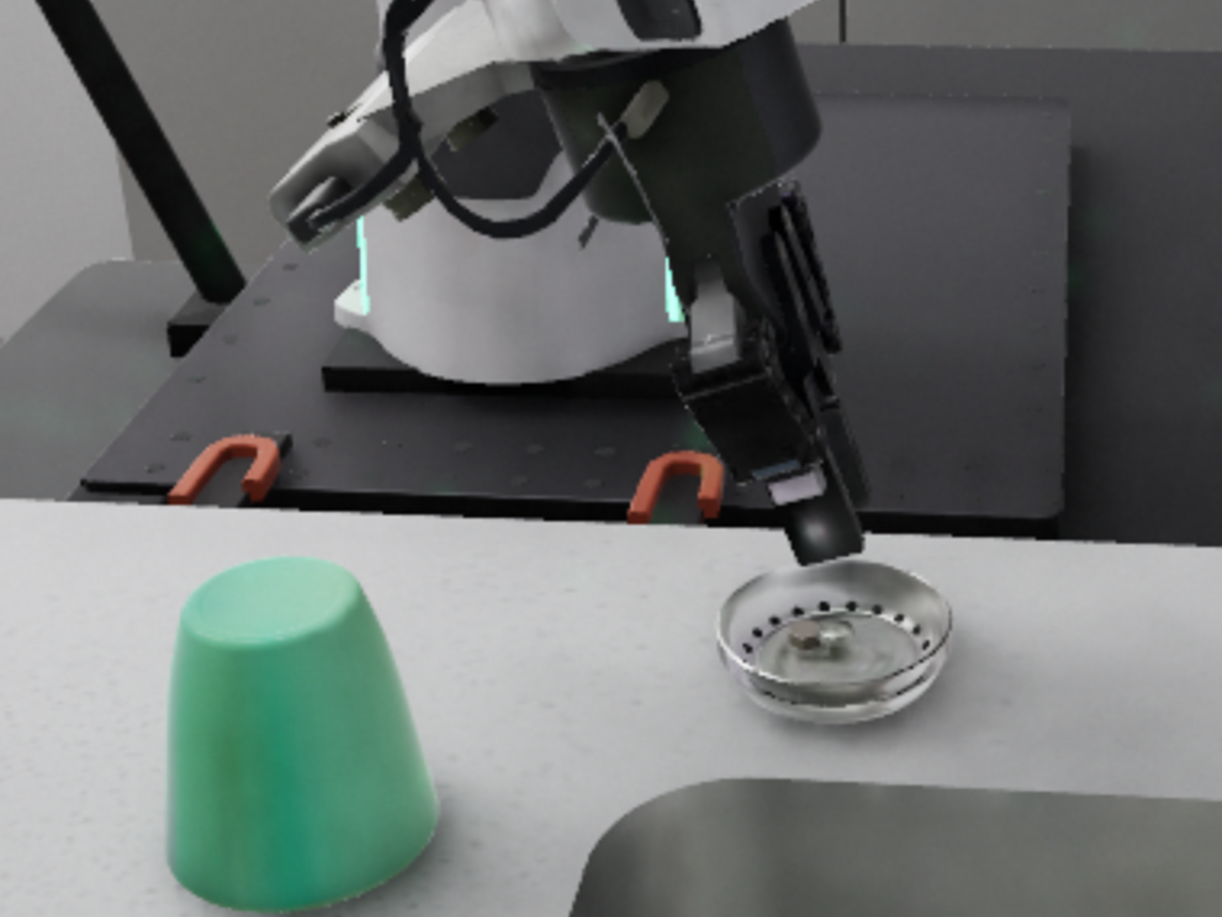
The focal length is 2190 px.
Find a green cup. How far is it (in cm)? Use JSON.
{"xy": [255, 764], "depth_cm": 59.8}
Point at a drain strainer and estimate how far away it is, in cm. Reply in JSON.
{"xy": [853, 641], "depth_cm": 72.8}
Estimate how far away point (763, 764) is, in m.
0.674
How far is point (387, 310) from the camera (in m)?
1.018
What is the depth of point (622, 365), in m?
1.005
